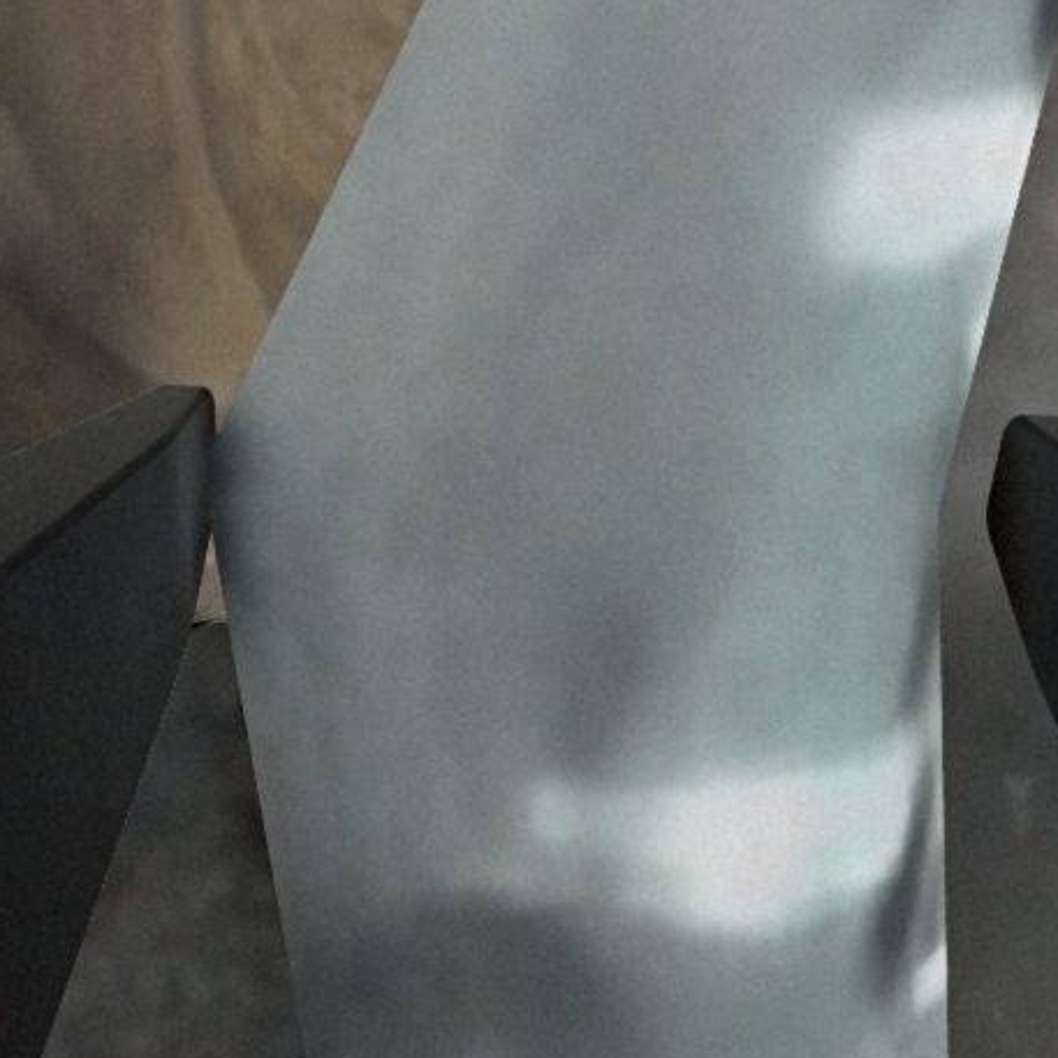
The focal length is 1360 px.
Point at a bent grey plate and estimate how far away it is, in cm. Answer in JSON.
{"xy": [667, 570], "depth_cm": 10.4}
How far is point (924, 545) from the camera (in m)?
0.111
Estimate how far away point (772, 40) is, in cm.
10.9
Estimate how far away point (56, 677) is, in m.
0.079
